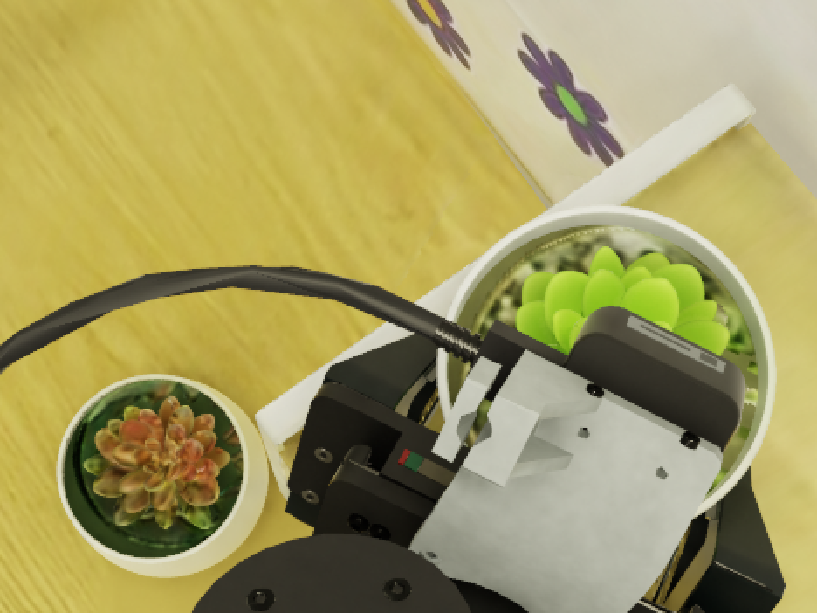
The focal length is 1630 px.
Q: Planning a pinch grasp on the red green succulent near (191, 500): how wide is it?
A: About 10.1 centimetres.
